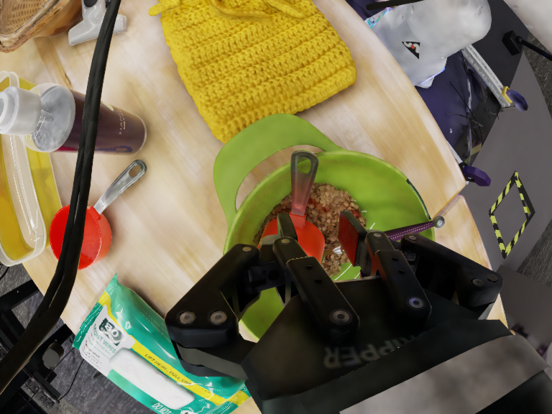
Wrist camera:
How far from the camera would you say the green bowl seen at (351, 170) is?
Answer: 0.236 m
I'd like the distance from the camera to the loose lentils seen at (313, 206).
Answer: 0.263 m
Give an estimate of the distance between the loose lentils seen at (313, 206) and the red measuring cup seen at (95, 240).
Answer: 0.255 m
